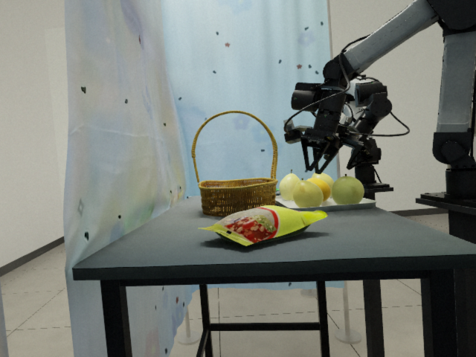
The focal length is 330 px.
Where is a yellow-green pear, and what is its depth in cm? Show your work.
Position in the image: (309, 198)
Opposite edges: (293, 193), (321, 191)
Apparent span = sqrt((321 - 293)^2 + (193 - 191)^2) = 28 px
Physical span: about 7.1 cm
Depth = focal length * physical span / apparent span = 330 * 7.1 / 28 = 83.7 cm
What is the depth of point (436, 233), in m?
0.54
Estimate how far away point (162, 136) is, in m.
1.16
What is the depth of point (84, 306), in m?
0.56
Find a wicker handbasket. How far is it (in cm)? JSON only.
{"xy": [245, 198], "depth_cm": 83.9}
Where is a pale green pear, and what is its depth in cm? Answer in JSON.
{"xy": [341, 189], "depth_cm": 82.5}
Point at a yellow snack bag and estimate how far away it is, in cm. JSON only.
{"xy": [272, 224], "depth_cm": 56.6}
